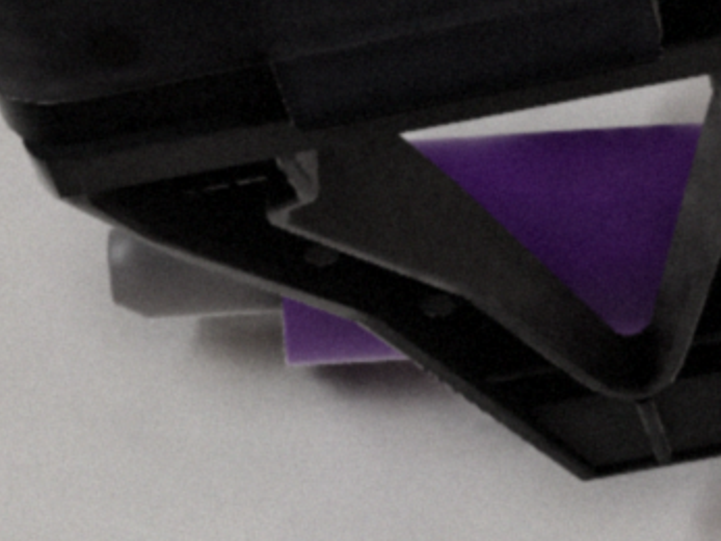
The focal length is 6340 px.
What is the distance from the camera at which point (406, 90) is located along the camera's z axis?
42.6 cm

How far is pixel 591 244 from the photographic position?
1.684 ft

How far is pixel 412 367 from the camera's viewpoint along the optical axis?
527 millimetres

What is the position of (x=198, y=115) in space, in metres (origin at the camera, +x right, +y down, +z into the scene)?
(-0.011, -0.011, 0.440)

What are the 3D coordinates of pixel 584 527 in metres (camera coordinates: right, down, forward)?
(0.018, 0.021, 0.515)

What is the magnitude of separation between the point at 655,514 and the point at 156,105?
3.59 inches

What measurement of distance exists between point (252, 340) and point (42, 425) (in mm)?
19

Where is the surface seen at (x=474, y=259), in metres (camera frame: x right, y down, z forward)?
(0.009, -0.001, 0.481)

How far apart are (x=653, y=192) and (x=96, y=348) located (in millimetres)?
50

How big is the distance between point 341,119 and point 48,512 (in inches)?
3.84

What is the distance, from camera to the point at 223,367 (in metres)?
0.53

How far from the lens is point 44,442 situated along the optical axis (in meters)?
0.52

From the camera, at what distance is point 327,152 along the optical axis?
466mm

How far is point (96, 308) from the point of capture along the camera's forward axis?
0.53m

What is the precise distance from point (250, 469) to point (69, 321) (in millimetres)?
22

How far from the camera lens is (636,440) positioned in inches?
19.79

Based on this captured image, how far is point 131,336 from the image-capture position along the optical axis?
1.737 feet

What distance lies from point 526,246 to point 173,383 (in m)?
0.03
